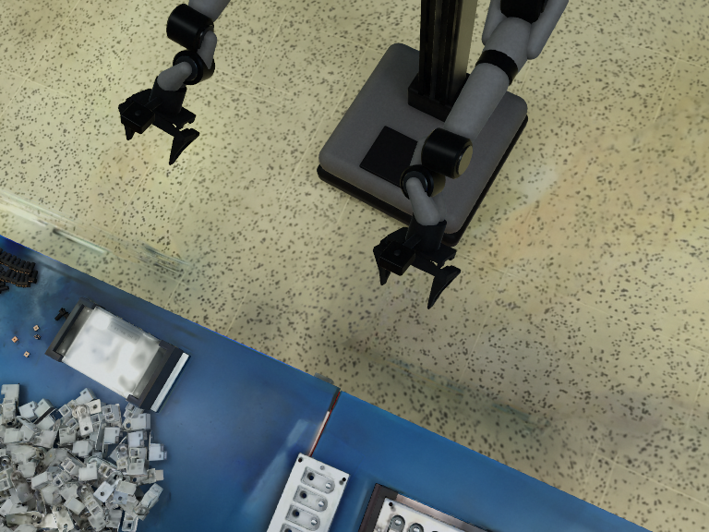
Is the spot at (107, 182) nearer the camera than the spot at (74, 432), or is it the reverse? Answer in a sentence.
Of the spot at (74, 432) and the spot at (107, 182), the one nearer the lens is the spot at (74, 432).

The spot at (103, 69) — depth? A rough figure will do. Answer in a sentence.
The depth of the spot at (103, 69) is 7 feet.

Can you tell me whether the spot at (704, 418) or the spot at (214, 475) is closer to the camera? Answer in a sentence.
Comparing the spot at (704, 418) and the spot at (214, 475), the smaller distance from the camera belongs to the spot at (214, 475).

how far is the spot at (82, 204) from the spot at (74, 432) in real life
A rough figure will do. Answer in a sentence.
The 3D distance between the spot at (74, 432) and the spot at (82, 204) comes to 4 feet.

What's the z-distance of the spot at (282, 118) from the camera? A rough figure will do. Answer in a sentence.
Looking through the camera, the spot at (282, 118) is about 7 feet away.

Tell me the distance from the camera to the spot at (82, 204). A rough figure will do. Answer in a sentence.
The estimated depth of the spot at (82, 204) from the camera is 7 feet.

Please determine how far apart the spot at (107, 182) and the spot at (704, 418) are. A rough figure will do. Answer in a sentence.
The real-world distance between the spot at (107, 182) and the spot at (704, 418) is approximately 6 feet.

